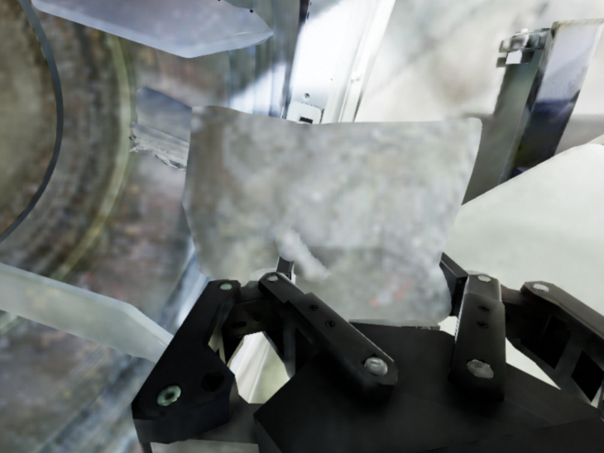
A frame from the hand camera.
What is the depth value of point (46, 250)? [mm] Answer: Roughly 581 millimeters.
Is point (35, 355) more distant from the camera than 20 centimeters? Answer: Yes.
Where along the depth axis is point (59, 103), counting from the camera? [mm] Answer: Approximately 592 millimeters.
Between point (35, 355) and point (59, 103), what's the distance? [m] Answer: I'd say 0.493 meters.
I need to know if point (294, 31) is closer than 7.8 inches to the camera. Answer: No.
